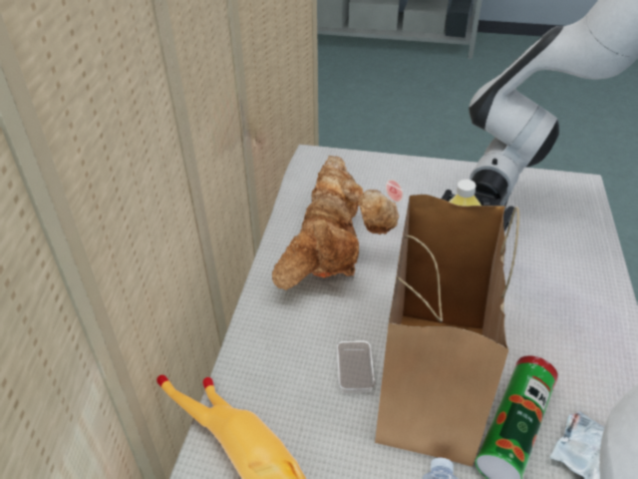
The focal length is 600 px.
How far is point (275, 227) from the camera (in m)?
1.350
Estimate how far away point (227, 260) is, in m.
1.551
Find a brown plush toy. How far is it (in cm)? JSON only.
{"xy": [338, 202], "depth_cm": 125.0}
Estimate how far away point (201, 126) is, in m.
1.249
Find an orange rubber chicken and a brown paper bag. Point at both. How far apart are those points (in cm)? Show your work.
Orange rubber chicken: pixel (254, 441), depth ≈ 85.5 cm
Brown paper bag: pixel (468, 290), depth ≈ 105.4 cm
Gap in the image plane ≈ 40.7 cm
Depth gap = 105.4 − 85.5 = 19.9 cm
Total distance = √(gap in the image plane² + depth gap²) = √(40.7² + 19.9²) = 45.3 cm
